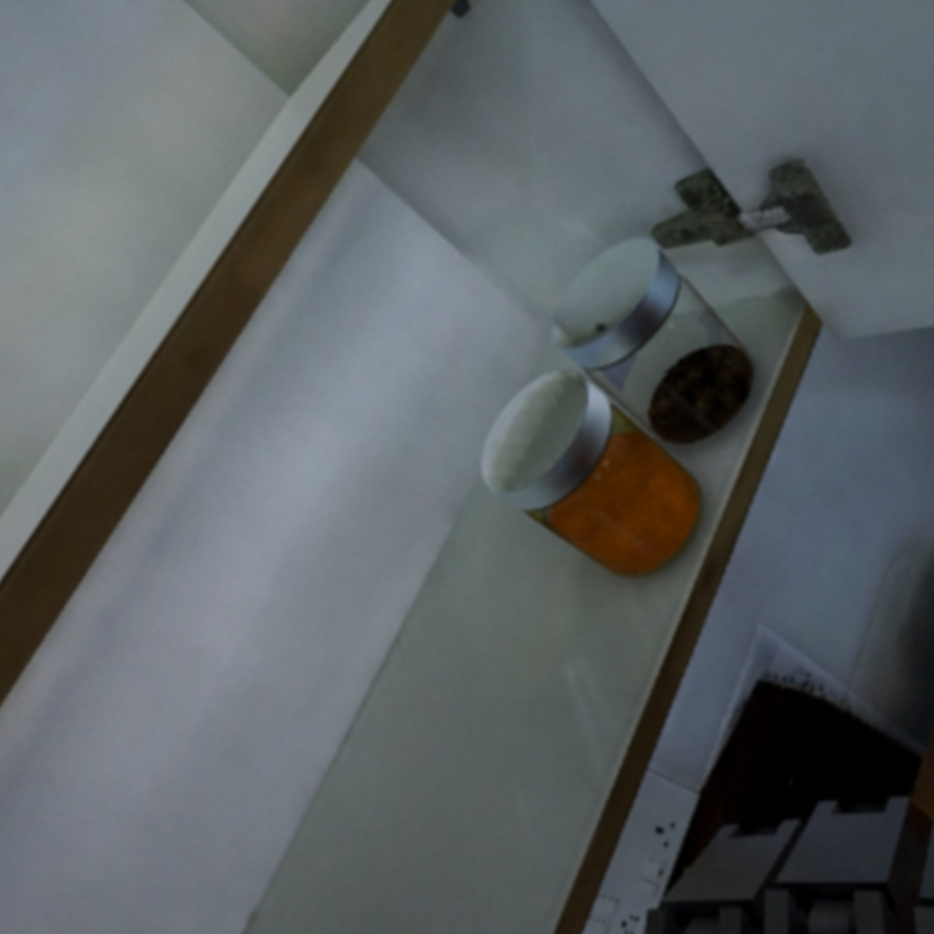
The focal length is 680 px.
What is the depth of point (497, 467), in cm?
38.4
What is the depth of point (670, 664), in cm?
38.5
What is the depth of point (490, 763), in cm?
43.6
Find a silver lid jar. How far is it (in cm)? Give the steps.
Pixel: (640, 527)
Edges: (586, 555), (667, 452)
Size in the image = √((667 − 586)² + (555 − 452)²) = 131 px
Physical size ≈ 7.8 cm
Distance from the camera = focal length × physical size / size in the image = 680 × 7.8 / 131 = 40.5 cm
